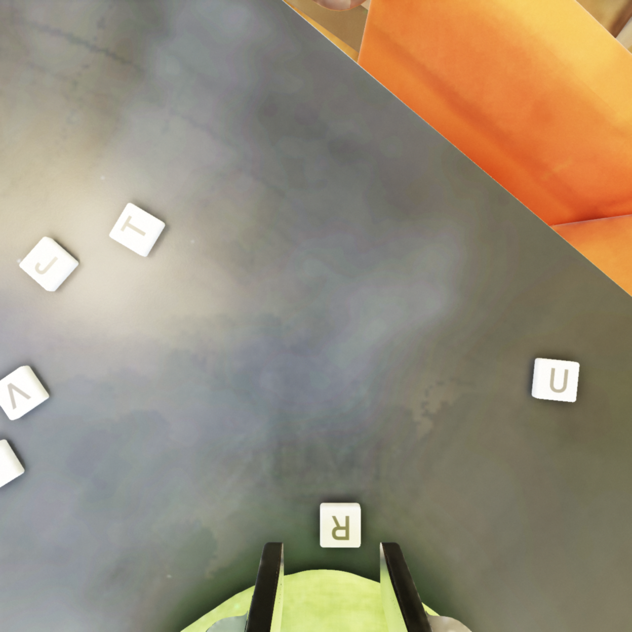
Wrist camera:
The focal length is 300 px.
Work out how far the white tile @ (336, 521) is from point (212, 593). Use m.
0.070 meters
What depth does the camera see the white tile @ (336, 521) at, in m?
0.138 meters
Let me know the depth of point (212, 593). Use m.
0.143 meters
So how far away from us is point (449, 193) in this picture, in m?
0.144 meters
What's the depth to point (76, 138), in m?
0.144 meters
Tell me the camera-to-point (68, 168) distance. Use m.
0.144 meters
